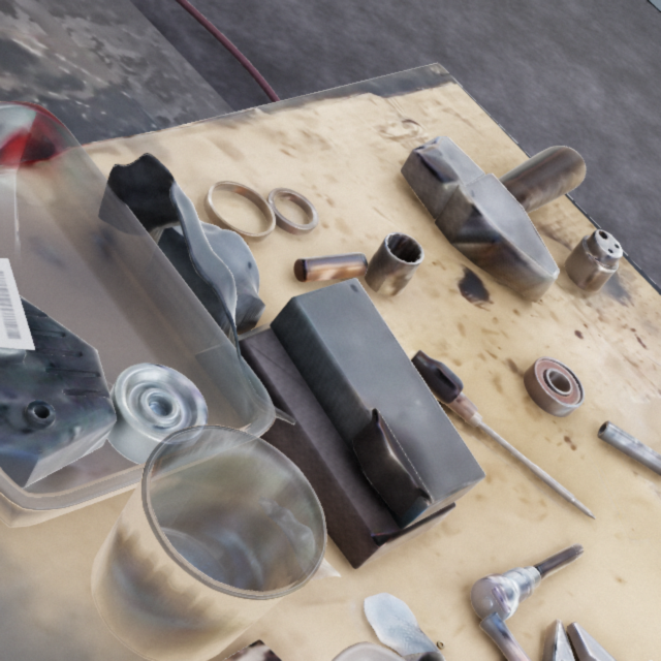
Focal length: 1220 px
- Let me check the distance from the silver adjustable wrench at pixel column 561, row 644 to the hammer at pixel column 492, row 213. Give it in inches. Number only.
= 12.2
- What depth would a depth sensor at the camera report for the metal cylinder at pixel column 590, row 251, in inches? Number only.
= 34.3
- Pick the farther one: the hammer at pixel column 492, row 213 or the silver adjustable wrench at pixel column 561, row 644.
= hammer
